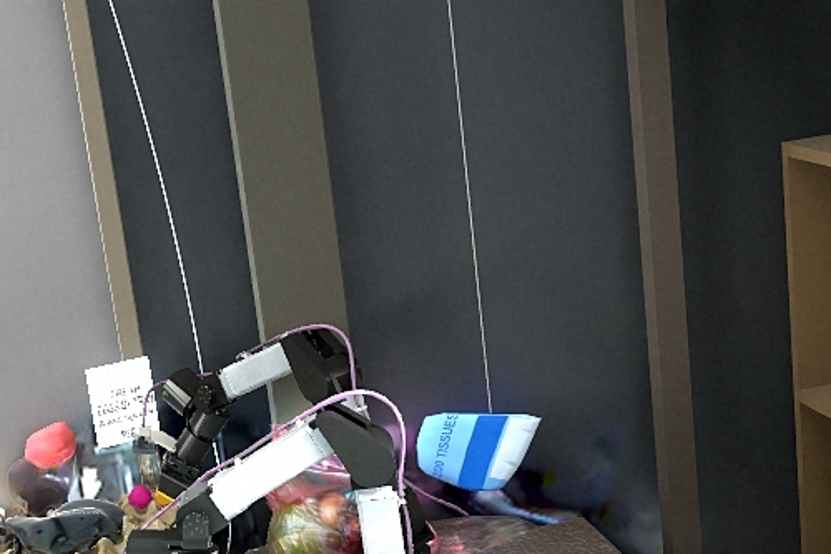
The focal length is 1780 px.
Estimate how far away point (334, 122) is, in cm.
337.9
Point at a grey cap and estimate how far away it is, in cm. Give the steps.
Pixel: (87, 514)
Opposite edges: (20, 542), (124, 513)
Size in pixels = sqrt((124 - 20)**2 + (542 - 513)**2) = 108 px
True size ~ 20.1 cm
Distance = focal length * true size / size in pixels = 1780 * 20.1 / 108 = 331.3 cm
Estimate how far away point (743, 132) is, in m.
3.50
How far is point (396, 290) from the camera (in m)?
3.49
